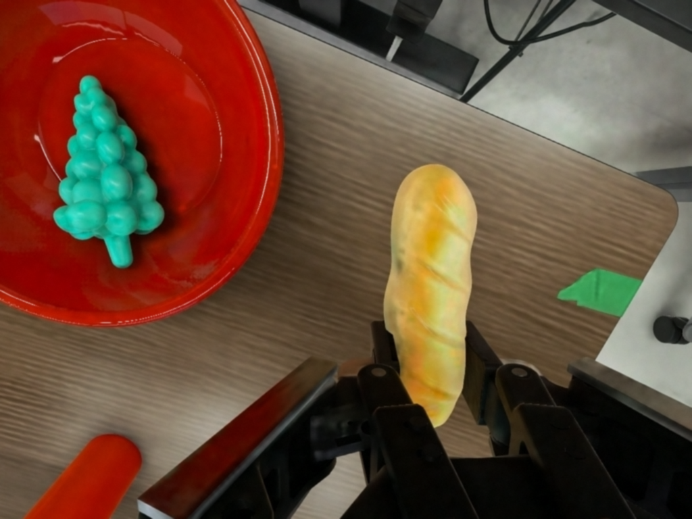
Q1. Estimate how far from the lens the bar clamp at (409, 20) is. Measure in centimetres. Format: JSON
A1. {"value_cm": 25.1}

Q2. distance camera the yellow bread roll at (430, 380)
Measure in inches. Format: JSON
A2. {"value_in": 5.9}

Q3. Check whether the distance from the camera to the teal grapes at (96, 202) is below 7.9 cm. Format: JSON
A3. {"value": false}

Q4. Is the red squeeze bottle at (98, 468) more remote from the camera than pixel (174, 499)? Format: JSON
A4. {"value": true}

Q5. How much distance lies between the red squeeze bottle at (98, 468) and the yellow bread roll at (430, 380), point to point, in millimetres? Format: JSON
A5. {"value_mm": 197}

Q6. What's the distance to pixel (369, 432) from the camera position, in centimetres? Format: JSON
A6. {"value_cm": 10.6}

